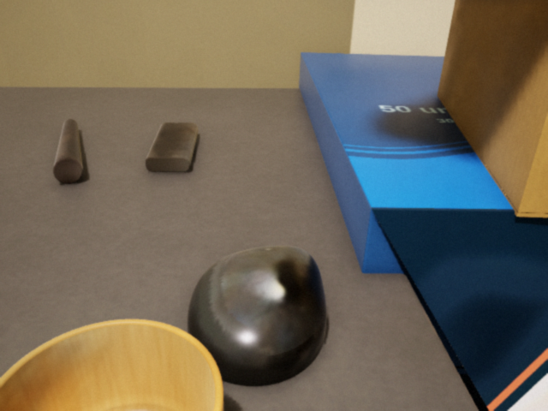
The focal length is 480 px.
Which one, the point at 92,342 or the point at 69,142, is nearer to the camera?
the point at 92,342

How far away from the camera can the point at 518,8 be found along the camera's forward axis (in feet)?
1.09

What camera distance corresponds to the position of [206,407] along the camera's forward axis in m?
0.19

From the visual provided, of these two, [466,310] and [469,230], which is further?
[466,310]

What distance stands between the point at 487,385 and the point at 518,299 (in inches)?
3.04

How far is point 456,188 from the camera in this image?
13.30 inches

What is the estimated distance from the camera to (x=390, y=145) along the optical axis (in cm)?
40.6

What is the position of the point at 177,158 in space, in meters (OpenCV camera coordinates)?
(-0.092, -0.045, 0.461)

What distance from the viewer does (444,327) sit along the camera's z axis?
1.128 ft

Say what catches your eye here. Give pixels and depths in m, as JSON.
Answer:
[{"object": "grey-brown cylinder", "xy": [66, 175], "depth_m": 0.435}, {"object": "dark rectangular block", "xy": [182, 136], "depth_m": 0.509}]

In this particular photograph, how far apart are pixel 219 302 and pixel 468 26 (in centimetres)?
35.6

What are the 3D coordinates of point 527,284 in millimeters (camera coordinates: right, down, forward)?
(174, 55, 333)

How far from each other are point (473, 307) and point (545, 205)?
0.09 meters

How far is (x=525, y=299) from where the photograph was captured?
1.107 feet

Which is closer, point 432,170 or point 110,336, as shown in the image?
point 110,336

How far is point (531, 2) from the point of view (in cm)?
31.3

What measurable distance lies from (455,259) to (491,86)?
0.480 feet

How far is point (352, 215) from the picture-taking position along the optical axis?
0.37 metres
